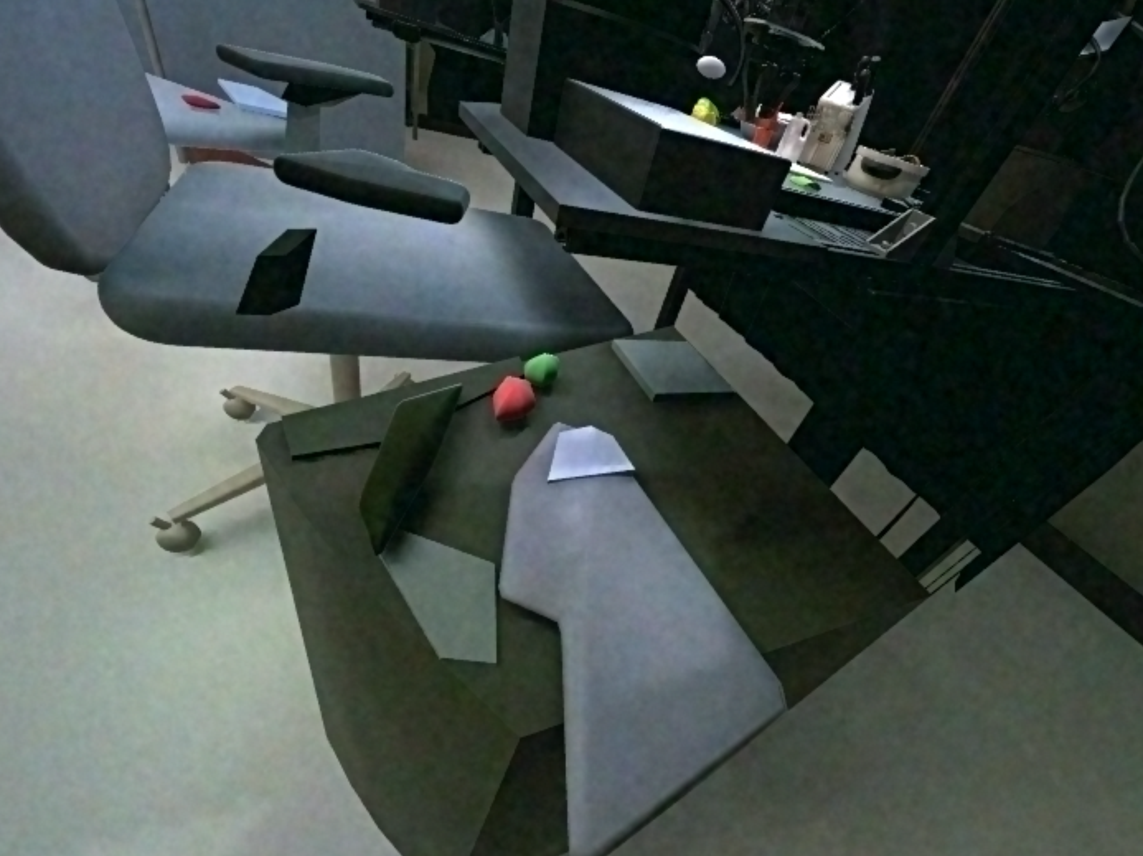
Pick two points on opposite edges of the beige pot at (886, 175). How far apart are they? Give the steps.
Physical size ≈ 10.8 cm
Opposite edges: (851, 165), (916, 187)
Size in the image = √((916 − 851)² + (187 − 165)²) = 69 px
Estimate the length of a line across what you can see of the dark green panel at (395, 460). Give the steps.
Physical size ≈ 3.6 cm
Opposite edges: (378, 453), (428, 473)
Size in the image = √((428 − 378)² + (473 − 453)²) = 54 px
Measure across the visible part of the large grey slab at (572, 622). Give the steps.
Physical size ≈ 17.6 cm
Opposite edges: (506, 524), (689, 793)
Size in the image = √((689 − 506)² + (793 − 524)²) = 325 px
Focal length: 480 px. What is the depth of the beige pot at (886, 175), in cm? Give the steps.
Depth = focal length × physical size ÷ size in the image = 480 × 10.8 ÷ 69 = 75.1 cm
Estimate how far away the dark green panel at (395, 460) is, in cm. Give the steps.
Depth = focal length × physical size ÷ size in the image = 480 × 3.6 ÷ 54 = 32.0 cm
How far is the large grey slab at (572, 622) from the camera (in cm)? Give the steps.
Depth = focal length × physical size ÷ size in the image = 480 × 17.6 ÷ 325 = 26.0 cm
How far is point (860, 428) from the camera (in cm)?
48.7
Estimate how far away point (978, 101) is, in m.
0.923
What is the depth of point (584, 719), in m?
0.237
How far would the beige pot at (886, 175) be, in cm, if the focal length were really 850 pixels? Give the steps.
Depth = focal length × physical size ÷ size in the image = 850 × 10.8 ÷ 69 = 133.0 cm
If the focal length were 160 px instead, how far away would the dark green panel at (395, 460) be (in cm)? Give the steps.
Depth = focal length × physical size ÷ size in the image = 160 × 3.6 ÷ 54 = 10.7 cm
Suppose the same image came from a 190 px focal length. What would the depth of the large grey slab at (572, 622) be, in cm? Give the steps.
Depth = focal length × physical size ÷ size in the image = 190 × 17.6 ÷ 325 = 10.3 cm
